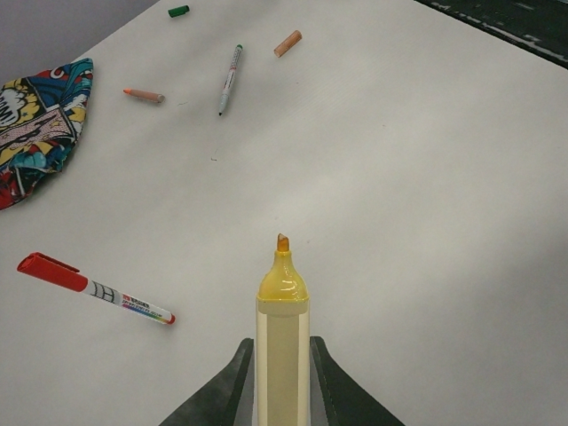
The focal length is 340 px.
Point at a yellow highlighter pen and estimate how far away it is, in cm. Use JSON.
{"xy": [272, 296], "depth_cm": 14.5}
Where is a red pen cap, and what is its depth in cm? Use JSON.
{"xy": [59, 277], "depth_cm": 21.6}
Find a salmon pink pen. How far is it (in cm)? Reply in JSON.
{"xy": [144, 95], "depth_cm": 51.7}
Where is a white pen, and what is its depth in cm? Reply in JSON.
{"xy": [148, 308], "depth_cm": 28.4}
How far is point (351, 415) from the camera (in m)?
0.101
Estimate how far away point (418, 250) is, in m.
0.268
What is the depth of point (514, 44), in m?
0.337
